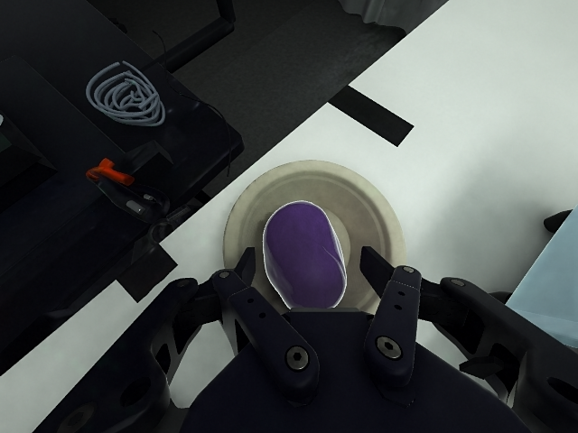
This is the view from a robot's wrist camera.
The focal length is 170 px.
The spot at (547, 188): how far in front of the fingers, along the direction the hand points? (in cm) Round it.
roughly 7 centimetres

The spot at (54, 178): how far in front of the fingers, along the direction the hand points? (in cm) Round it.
roughly 10 centimetres

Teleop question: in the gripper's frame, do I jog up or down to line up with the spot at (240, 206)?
up

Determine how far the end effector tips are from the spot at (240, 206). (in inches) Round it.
roughly 3 inches

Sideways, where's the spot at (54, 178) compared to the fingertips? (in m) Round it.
left: 0.34 metres

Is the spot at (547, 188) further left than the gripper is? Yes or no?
no

